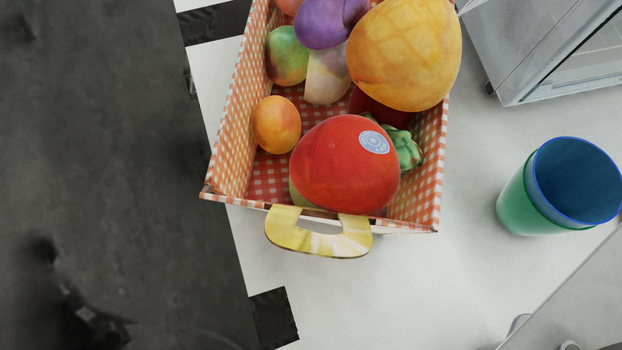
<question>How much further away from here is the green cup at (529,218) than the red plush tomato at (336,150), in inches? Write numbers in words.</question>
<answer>three inches</answer>
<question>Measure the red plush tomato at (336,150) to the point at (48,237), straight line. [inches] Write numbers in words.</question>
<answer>forty-three inches</answer>
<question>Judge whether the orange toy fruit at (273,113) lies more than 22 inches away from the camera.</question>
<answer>nope</answer>
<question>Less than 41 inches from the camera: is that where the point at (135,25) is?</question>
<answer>nope</answer>
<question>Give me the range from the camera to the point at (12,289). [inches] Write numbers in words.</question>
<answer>forty-three inches</answer>
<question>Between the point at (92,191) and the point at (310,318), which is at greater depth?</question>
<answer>the point at (92,191)</answer>
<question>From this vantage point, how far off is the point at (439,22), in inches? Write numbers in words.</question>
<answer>thirteen inches</answer>
